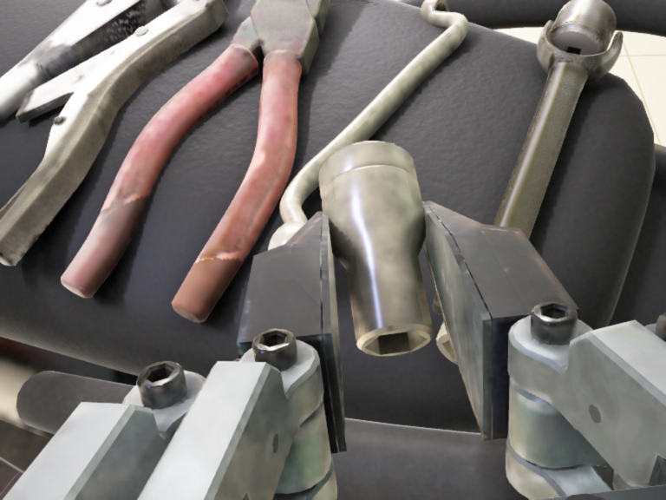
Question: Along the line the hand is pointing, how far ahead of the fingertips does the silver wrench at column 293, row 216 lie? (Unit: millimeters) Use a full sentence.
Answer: The forward distance from the fingertips along the tool axis to the silver wrench at column 293, row 216 is 57mm.

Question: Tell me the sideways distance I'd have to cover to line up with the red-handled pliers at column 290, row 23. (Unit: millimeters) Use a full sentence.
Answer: The lateral shift required before the jaws line up with the red-handled pliers at column 290, row 23 is 23mm to the left.

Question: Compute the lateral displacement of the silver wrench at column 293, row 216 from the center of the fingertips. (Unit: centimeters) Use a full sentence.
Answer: The lateral move that lines the hand up with the silver wrench at column 293, row 216 is 2.0cm to the left.

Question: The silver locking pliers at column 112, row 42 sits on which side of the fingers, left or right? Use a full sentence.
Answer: The silver locking pliers at column 112, row 42 lies to the gripper's left.

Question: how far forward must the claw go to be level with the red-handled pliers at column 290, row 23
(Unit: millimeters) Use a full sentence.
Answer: The along-axis distance from the fingertips to the red-handled pliers at column 290, row 23 works out to 156mm.

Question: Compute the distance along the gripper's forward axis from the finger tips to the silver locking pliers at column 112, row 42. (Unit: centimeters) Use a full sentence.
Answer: Along the gripper's pointing direction, the silver locking pliers at column 112, row 42 lies ahead of the fingertips by 18.0cm.

